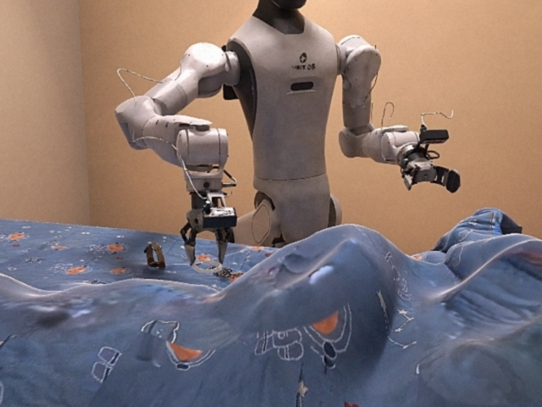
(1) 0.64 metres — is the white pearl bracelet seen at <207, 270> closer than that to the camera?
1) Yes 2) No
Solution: 2) No
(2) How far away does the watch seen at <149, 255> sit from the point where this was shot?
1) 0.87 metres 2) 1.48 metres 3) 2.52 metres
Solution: 2) 1.48 metres
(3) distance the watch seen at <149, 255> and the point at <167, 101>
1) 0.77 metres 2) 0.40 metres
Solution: 2) 0.40 metres
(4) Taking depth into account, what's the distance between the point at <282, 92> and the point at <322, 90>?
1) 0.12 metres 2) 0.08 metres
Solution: 1) 0.12 metres
